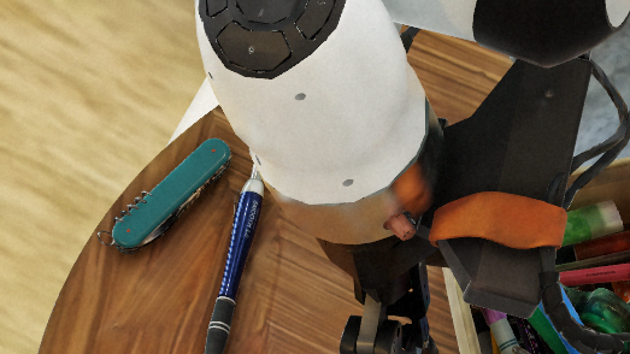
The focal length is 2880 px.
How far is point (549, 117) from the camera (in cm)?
141.4
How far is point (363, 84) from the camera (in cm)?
128.8
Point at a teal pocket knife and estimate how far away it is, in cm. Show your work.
Position in the image: (165, 201)
Opposite edges: (116, 246), (227, 144)
Apparent size = √((227 − 116)² + (246 − 144)²) = 151 px
Physical size ≈ 9.2 cm
Depth = focal length × physical size ÷ apparent size = 2880 × 9.2 ÷ 151 = 175.5 cm
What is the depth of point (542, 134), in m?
1.411
